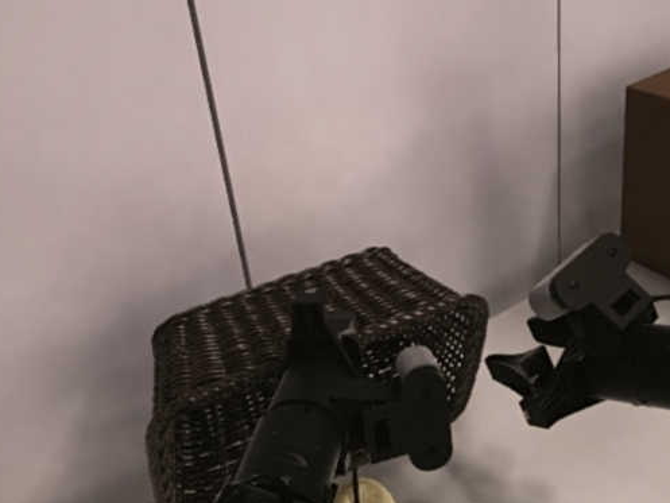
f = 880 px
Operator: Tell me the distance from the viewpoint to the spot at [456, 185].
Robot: 98 cm
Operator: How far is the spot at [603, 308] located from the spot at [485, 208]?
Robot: 44 cm
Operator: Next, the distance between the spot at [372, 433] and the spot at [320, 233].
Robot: 36 cm
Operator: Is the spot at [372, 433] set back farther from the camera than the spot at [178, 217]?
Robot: No
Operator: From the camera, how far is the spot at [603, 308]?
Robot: 59 cm
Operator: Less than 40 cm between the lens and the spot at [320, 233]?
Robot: No
